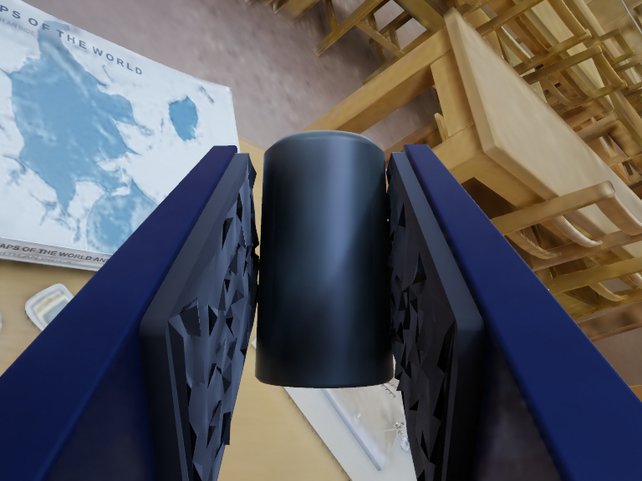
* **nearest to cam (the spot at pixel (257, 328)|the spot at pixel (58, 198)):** The spot at pixel (257, 328)
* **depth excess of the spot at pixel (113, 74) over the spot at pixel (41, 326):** 101 millimeters
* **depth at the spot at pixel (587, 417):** 32 millimeters
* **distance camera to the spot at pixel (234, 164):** 83 millimeters
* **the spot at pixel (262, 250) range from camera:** 86 millimeters
